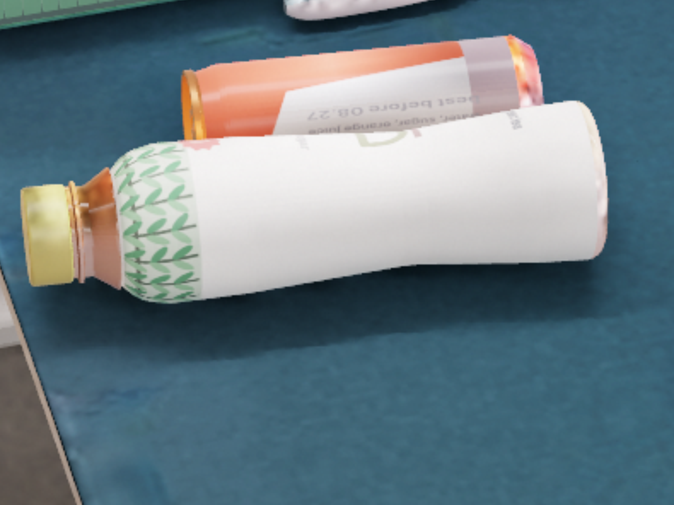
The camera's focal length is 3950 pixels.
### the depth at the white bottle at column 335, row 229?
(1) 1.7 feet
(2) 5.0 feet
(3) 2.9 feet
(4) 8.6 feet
(2) 5.0 feet

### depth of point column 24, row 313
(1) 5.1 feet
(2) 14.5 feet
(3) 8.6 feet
(1) 5.1 feet

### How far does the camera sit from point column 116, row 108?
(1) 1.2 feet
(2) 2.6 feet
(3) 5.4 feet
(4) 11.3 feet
(3) 5.4 feet

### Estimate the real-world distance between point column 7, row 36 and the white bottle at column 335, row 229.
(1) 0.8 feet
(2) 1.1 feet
(1) 0.8 feet

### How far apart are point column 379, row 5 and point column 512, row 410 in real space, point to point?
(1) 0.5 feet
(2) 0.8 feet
(2) 0.8 feet

